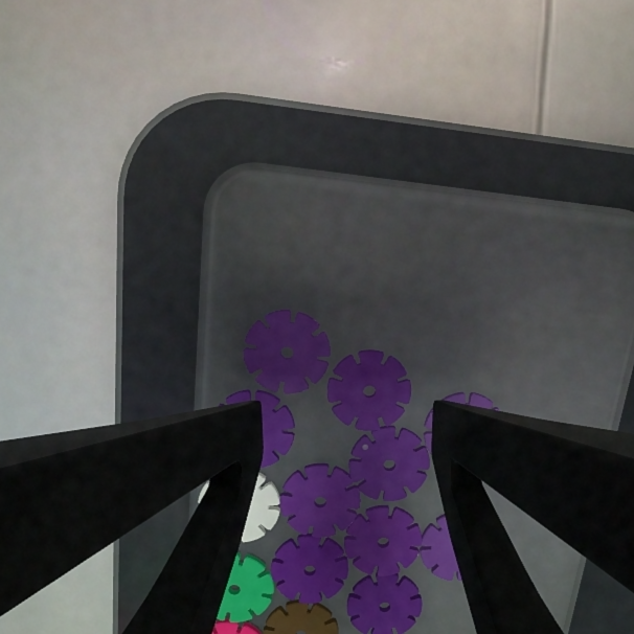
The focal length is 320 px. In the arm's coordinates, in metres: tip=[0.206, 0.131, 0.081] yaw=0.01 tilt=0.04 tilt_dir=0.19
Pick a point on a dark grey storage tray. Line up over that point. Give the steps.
Dark grey storage tray: at (553, 331)
Going straight down, the gripper lands at: (345, 361)
Gap right in the image ≈ 0.082 m
Gap up in the image ≈ 0.011 m
Image right, in the arm's axes = (cos(yaw), sin(yaw)) = (cos(0.01), sin(0.01)) = (1.000, 0.010)
Image up, in the arm's axes = (-sin(yaw), cos(yaw)) = (-0.010, 1.000)
Move = gap right · image right + gap up · image up = 0.082 · (1.000, 0.010) + 0.011 · (-0.010, 1.000) = (0.082, 0.012) m
New position = tip + move = (0.206, 0.131) + (0.082, 0.012) = (0.288, 0.143) m
Length of the move = √(0.082² + 0.012²) = 0.083 m
Lined up to begin with (within 0.02 m)? 0.083 ≥ 0.02, so no
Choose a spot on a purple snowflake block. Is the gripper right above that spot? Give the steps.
Purple snowflake block: at (389, 550)
Going straight down, the gripper lands at: (345, 361)
Gap right in the image ≈ 0.019 m
Gap up in the image ≈ -0.083 m
Image right, in the arm's axes = (cos(yaw), sin(yaw)) = (cos(0.01), sin(0.01)) = (1.000, 0.010)
Image up, in the arm's axes = (-sin(yaw), cos(yaw)) = (-0.010, 1.000)
Move = gap right · image right + gap up · image up = 0.019 · (1.000, 0.010) + (-0.083) · (-0.010, 1.000) = (0.020, -0.083) m
New position = tip + move = (0.206, 0.131) + (0.020, -0.083) = (0.226, 0.048) m
Length of the move = √(0.020² + (-0.083)²) = 0.085 m
Lined up (within 0.02 m)? 0.085 ≥ 0.02, so no
